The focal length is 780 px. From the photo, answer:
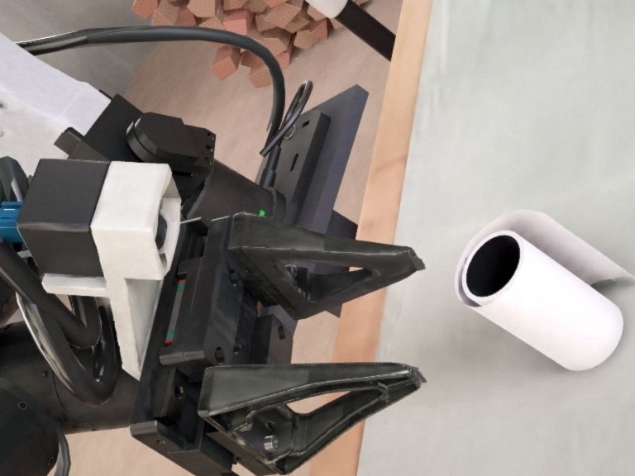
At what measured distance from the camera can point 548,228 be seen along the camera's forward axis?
0.280 meters

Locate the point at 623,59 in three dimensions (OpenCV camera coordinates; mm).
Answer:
(139, -81, 355)

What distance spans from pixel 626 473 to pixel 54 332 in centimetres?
20.4

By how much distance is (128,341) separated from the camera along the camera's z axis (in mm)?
288

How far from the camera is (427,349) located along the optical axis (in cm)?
36.8

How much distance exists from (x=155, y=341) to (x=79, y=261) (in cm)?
6.0

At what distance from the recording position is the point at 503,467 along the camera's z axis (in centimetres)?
29.9

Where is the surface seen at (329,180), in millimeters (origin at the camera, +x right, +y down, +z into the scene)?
(8, -39, 529)

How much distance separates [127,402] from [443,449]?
0.439 ft

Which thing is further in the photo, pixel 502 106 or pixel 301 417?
pixel 502 106

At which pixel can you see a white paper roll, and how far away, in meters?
(522, 263), 0.259 meters

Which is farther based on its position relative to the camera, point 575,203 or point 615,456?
point 575,203

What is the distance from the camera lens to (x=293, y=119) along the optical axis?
530 millimetres

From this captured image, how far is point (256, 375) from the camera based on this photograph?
28.4 centimetres

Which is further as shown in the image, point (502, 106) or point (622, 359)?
point (502, 106)

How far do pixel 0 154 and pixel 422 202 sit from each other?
9.69 inches

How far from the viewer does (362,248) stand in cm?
31.5

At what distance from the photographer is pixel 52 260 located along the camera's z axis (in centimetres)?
26.2
